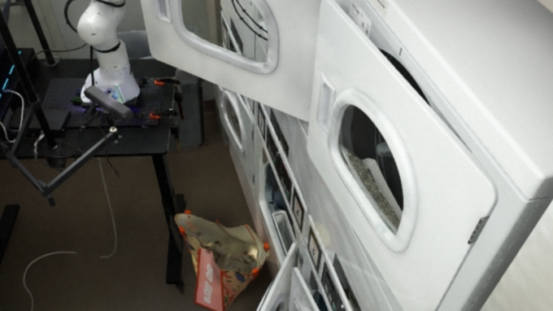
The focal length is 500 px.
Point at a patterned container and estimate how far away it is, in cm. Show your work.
Position in the image: (215, 285)
Endpoints: (195, 295), (225, 227)
Size in the image = √((225 − 195)² + (295 − 227)²) = 74 px
Real size ≈ 38.7 cm
Depth = focal length × real size ÷ size in the image = 500 × 38.7 ÷ 74 = 261.5 cm
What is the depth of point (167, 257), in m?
2.824
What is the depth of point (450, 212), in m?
0.825
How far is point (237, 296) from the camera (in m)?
2.691
